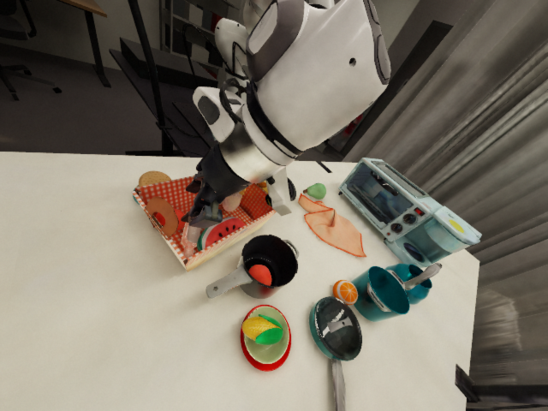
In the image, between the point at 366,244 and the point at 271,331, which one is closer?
the point at 271,331

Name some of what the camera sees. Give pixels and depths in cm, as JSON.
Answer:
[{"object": "toy corn", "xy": [263, 324], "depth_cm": 28.6}, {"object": "teal pot", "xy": [388, 288], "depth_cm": 47.5}, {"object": "teal frying pan", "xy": [338, 394], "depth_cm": 28.8}, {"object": "orange cloth", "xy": [323, 225], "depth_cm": 59.6}, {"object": "black pot", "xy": [271, 254], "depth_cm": 43.1}, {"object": "light blue toaster oven", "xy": [436, 234], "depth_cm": 57.5}]

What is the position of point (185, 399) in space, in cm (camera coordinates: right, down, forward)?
(-12.2, 26.8, 24.0)

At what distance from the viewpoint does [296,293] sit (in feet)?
1.354

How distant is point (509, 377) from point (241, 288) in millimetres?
1000

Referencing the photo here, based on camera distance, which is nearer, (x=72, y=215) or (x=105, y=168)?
(x=72, y=215)

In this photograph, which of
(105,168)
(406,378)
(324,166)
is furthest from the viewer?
(324,166)

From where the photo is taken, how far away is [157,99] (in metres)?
0.656

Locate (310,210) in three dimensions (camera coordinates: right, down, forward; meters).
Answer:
(0.137, 0.018, 0.651)

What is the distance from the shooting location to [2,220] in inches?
11.63

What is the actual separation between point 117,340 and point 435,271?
70.7 centimetres

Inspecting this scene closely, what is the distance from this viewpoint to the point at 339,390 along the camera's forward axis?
0.292 metres

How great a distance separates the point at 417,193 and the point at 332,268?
50.8 centimetres

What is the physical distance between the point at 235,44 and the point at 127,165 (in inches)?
22.81

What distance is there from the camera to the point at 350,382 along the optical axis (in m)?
0.330

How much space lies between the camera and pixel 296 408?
277mm

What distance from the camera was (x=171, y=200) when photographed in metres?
0.388

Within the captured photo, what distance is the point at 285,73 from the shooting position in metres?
0.148
